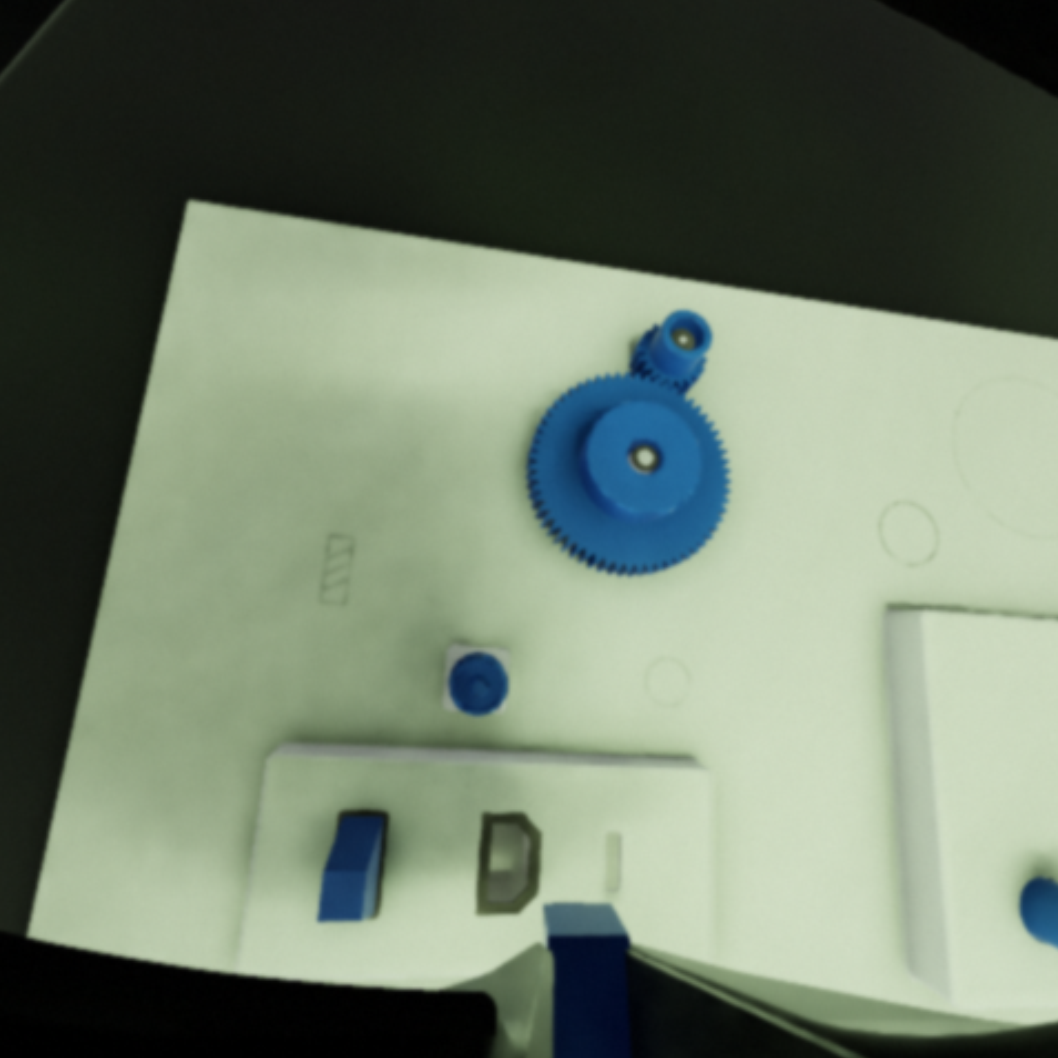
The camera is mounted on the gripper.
The estimated width of the small blue cylinder at pixel 477,684 is 13 millimetres.
The blue gear wheel at pixel 673,502 measures 61 millimetres across.
The distance of the small blue cylinder at pixel 477,684 from the blue gear wheel at pixel 673,502 is about 72 millimetres.
Between the small blue block at pixel 360,859 and the blue gear wheel at pixel 673,502, the lens is nearest to the small blue block.
